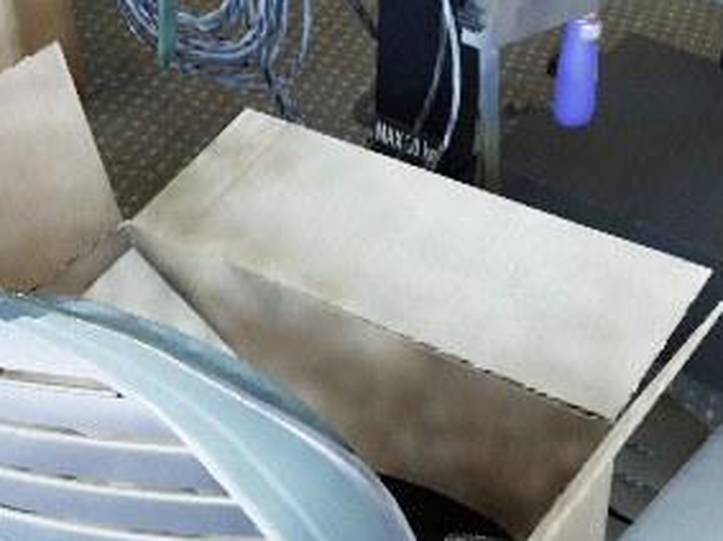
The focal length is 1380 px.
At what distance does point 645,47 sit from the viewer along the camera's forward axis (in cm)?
179.4

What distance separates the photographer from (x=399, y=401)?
28.48 inches

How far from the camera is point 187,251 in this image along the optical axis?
29.96 inches

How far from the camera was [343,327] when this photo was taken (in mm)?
717

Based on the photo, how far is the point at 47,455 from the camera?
35.4 centimetres

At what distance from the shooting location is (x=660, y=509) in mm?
450

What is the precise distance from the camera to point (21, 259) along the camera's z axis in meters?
0.728
